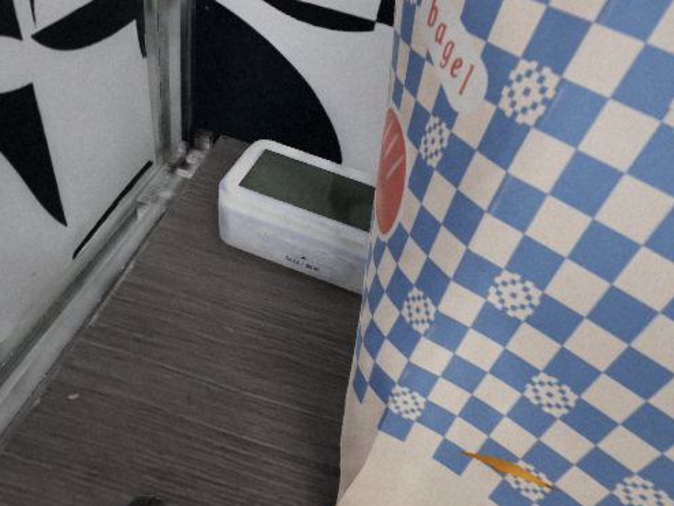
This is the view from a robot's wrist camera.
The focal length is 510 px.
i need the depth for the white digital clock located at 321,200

About 34.1 centimetres.

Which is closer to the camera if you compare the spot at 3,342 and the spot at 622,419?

That's the spot at 622,419.

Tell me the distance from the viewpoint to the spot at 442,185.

Roughly 14.7 centimetres from the viewpoint.

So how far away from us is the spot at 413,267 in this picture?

Approximately 16.2 centimetres.

